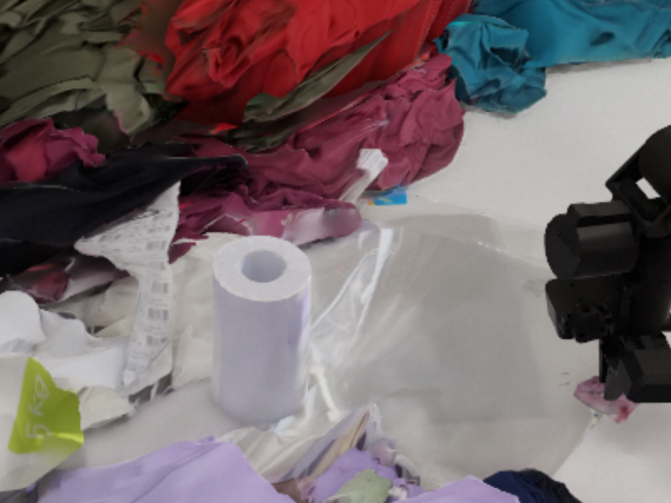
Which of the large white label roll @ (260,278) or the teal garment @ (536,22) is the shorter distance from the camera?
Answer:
The large white label roll is in front.
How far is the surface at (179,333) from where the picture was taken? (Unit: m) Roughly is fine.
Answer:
Roughly 3.0 m from the viewpoint.
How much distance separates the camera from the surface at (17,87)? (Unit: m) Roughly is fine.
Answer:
It's about 3.1 m away.
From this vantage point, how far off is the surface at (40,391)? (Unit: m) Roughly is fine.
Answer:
Depth: 2.8 m.
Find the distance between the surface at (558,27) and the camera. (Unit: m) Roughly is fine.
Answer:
Estimated at 3.3 m.
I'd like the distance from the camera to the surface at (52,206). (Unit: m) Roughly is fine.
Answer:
I'd say 3.0 m.
